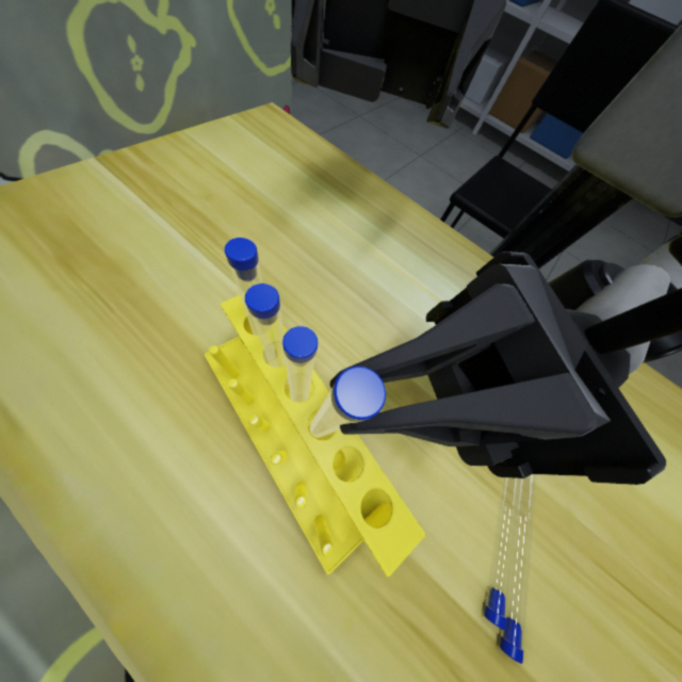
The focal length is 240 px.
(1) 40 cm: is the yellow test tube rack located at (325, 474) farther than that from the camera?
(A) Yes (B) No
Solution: (B)
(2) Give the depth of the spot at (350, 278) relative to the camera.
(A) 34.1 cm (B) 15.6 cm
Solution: (A)
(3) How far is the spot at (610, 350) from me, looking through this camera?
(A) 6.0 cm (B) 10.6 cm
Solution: (B)
